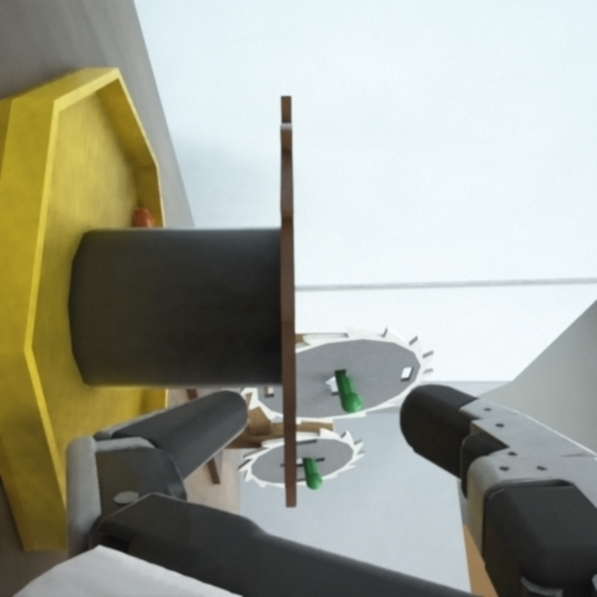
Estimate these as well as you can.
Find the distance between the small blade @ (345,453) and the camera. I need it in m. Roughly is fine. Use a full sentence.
In this image, the depth of the small blade @ (345,453) is roughly 0.61 m.
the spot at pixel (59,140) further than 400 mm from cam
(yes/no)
no
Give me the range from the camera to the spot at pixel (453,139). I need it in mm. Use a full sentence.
The spot at pixel (453,139) is at a depth of 447 mm.
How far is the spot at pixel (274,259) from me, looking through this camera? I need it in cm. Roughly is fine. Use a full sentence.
The spot at pixel (274,259) is at a depth of 22 cm.
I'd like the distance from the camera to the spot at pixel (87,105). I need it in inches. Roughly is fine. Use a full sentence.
The spot at pixel (87,105) is at a depth of 9 in.
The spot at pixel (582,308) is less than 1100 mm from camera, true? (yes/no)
yes
